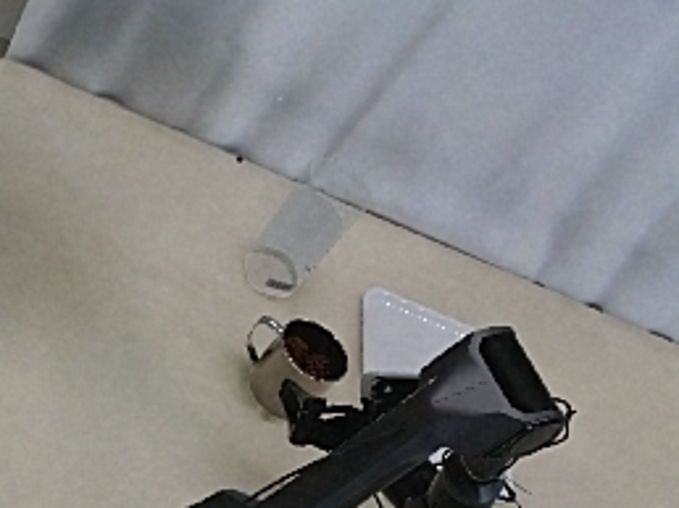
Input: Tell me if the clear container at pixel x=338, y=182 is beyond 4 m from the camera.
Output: No.
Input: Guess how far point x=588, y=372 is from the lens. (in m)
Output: 2.19 m.
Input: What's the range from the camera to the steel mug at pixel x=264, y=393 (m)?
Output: 1.82 m.
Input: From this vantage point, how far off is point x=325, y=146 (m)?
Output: 2.09 m.
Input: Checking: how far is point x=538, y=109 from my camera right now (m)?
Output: 2.06 m.
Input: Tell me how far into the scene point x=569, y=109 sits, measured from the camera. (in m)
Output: 2.06 m.
